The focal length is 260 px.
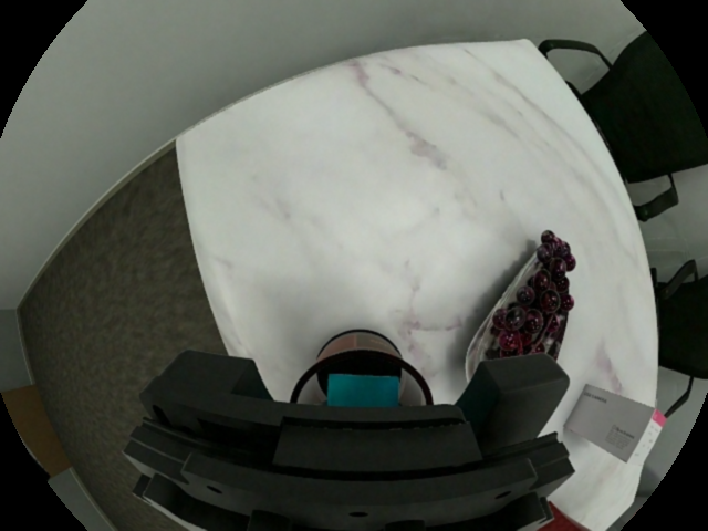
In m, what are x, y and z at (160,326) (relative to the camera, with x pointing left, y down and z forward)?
(0.900, 0.286, 0.950)

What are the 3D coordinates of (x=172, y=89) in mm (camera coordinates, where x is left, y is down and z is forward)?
(752, -730, 705)

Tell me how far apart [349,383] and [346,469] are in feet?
0.366

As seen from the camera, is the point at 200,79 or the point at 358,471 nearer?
the point at 358,471

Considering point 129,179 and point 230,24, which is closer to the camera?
point 230,24

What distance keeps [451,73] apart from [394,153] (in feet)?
0.540

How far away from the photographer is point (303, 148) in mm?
253

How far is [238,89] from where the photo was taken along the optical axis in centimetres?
91.0

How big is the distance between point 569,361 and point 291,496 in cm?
36.0

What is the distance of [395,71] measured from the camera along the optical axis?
26.2cm

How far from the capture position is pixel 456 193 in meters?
0.247

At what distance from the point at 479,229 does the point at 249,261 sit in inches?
9.29

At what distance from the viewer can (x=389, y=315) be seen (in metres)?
0.238

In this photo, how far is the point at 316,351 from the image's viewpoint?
0.236 m

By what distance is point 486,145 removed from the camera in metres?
0.252

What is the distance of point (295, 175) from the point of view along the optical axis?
250 millimetres

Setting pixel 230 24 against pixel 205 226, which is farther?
pixel 230 24
